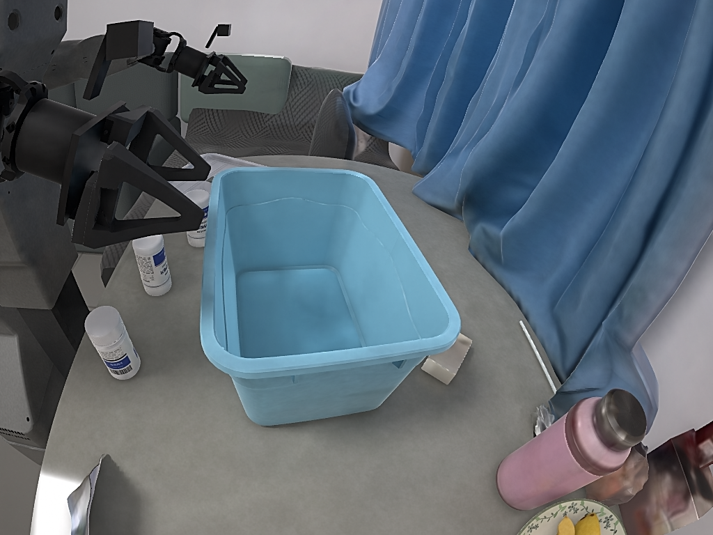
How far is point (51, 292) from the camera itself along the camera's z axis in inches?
18.21

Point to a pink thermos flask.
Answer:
(553,451)

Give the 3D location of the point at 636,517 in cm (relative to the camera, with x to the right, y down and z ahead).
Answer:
(37.5, 33.4, 25.7)

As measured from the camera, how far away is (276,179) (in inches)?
17.28

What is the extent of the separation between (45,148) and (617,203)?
66.3cm

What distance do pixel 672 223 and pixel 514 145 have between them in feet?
1.141

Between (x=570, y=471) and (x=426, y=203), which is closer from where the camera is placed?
(x=570, y=471)

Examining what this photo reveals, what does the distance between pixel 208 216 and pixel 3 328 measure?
74.1 centimetres

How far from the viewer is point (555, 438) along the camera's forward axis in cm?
25.6

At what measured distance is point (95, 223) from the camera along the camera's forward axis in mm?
166

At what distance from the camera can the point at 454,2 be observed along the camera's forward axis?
2.734 ft

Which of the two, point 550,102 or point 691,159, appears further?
point 550,102

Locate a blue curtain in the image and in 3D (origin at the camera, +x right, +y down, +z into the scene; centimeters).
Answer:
(505, 55), at (32.4, -46.1, 59.4)

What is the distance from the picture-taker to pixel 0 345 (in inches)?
19.53

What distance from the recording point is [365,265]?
454 millimetres

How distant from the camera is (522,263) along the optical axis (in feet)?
1.920

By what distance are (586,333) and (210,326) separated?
49.1 cm

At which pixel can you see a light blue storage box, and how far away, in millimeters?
[283, 320], 454 millimeters

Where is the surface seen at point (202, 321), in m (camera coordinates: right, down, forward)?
(-0.113, 0.040, 0.232)

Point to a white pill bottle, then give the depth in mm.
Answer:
[114, 355], 299 mm
